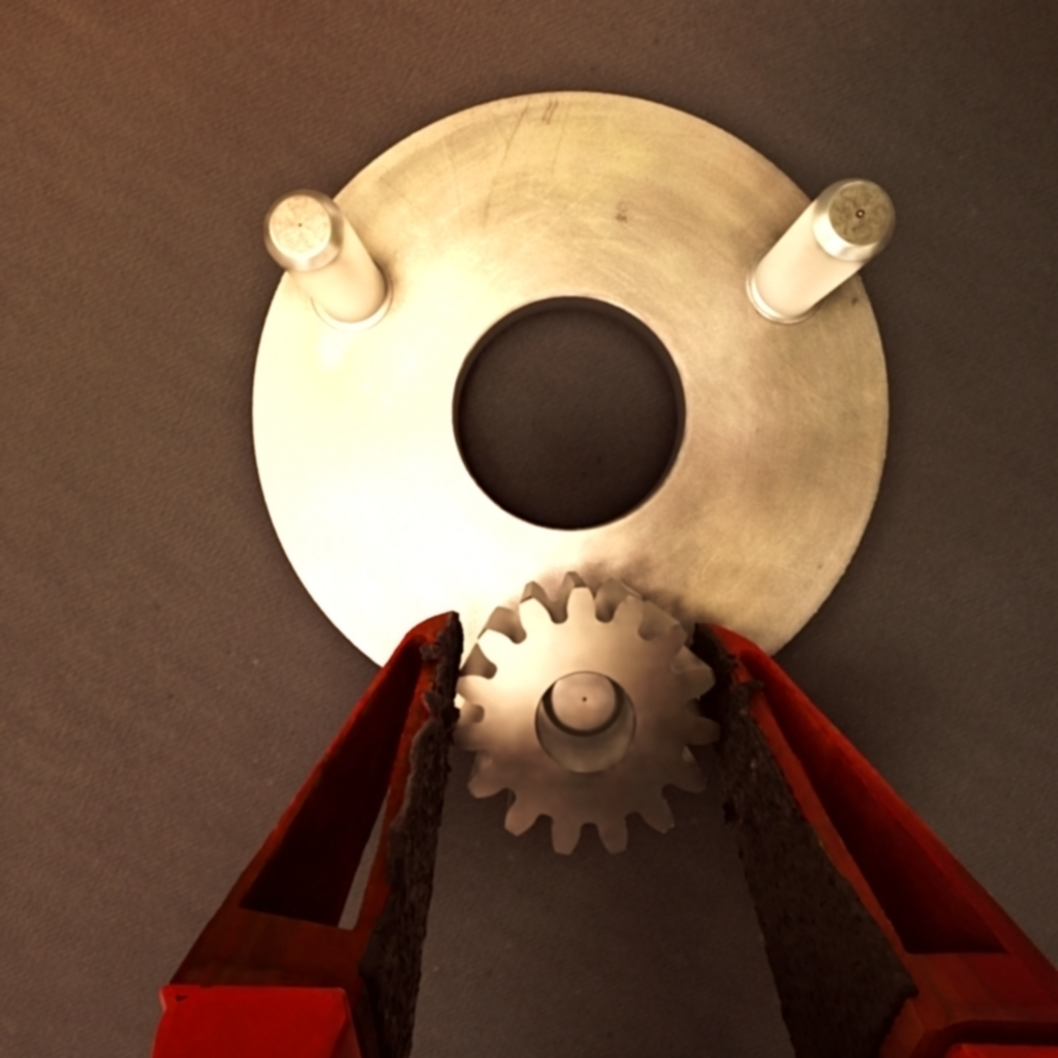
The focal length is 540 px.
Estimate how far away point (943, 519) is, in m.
0.124
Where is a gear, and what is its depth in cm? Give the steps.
Pixel: (661, 728)
Edge pixels: (510, 832), (659, 608)
Size in the image = √((659 - 510)² + (832 - 608)²) = 269 px
Physical size ≈ 4.3 cm
Distance = focal length × physical size / size in the image = 540 × 4.3 / 269 = 8.6 cm
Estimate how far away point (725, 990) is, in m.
0.125
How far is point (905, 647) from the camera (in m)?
0.124
